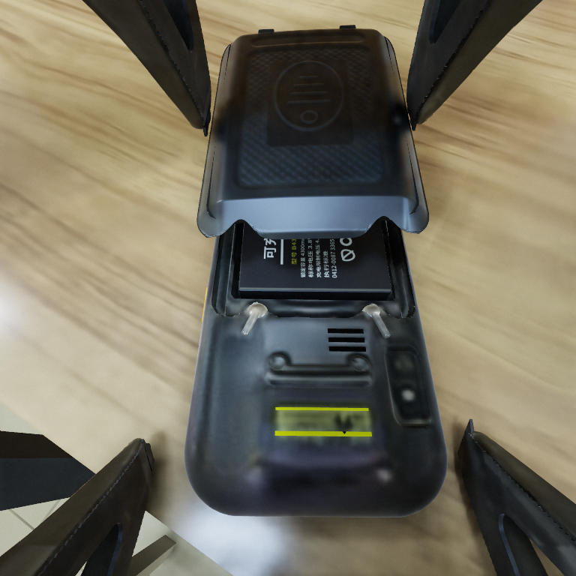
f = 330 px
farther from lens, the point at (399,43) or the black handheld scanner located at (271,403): The point at (399,43)
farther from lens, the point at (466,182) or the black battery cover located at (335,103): The point at (466,182)
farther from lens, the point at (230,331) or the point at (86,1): The point at (230,331)
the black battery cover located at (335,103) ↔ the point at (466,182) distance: 9.6 centimeters
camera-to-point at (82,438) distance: 10.5 centimeters
